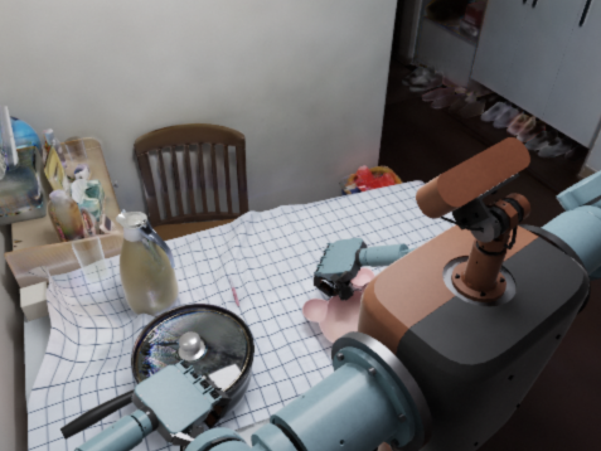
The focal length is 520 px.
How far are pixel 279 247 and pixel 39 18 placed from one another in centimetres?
104.8

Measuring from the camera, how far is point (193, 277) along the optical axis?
1457mm

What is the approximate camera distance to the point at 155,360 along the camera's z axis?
1101mm

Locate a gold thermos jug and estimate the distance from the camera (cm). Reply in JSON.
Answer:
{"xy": [154, 271], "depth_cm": 126.2}

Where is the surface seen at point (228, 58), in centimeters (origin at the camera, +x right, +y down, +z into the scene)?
(-27.3, -63.1, 195.9)

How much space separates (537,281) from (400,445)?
0.908 ft

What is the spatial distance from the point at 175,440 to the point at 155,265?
54.6cm

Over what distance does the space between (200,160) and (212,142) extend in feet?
0.325

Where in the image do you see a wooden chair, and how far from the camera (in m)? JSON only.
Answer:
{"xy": [216, 136], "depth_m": 2.034}

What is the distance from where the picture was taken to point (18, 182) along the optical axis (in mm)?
1520

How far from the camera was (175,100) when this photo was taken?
196.6 centimetres

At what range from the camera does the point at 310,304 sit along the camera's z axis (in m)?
1.321

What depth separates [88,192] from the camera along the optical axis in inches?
62.39

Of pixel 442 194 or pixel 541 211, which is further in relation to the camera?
pixel 541 211

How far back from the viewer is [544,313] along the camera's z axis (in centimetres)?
66.5

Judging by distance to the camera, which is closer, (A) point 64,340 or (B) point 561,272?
(B) point 561,272

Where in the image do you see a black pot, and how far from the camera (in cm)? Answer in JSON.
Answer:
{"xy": [243, 384], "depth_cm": 109.9}

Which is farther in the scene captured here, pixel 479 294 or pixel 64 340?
pixel 64 340

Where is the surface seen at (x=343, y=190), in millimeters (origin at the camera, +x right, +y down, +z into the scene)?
(202, -166, 2524)

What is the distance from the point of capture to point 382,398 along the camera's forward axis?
2.082ft
